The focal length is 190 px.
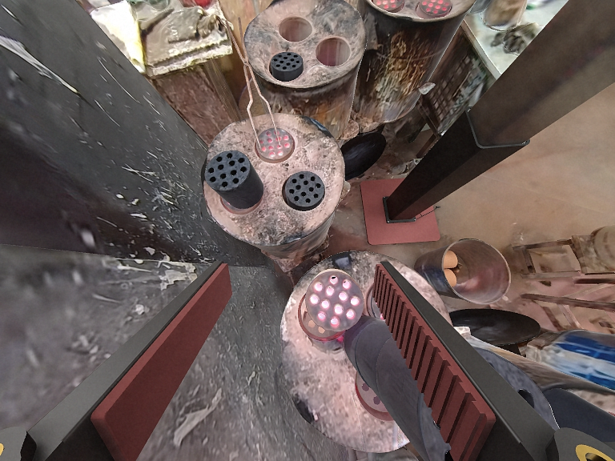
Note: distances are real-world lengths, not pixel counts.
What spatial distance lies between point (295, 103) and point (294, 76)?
0.080 metres

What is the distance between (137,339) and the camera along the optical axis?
0.059m

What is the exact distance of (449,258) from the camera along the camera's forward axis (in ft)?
3.446

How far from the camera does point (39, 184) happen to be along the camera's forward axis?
0.247 metres

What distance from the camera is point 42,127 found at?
10.72 inches

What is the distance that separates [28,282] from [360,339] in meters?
0.401

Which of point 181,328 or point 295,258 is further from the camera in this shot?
point 295,258

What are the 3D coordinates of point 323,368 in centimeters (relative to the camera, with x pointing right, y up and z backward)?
(3.1, -27.4, -37.7)

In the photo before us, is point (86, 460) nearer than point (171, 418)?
Yes

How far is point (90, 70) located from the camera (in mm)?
389

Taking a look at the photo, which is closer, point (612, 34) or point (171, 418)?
point (171, 418)

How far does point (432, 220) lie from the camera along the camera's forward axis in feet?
4.196

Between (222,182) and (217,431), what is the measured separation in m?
0.435

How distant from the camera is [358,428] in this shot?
0.350 m

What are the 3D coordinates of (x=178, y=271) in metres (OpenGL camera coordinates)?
(-0.268, -0.086, -0.394)

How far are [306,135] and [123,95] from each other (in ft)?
1.469

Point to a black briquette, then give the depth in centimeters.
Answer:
[234, 175], 39.5 centimeters

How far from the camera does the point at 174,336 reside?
64 millimetres
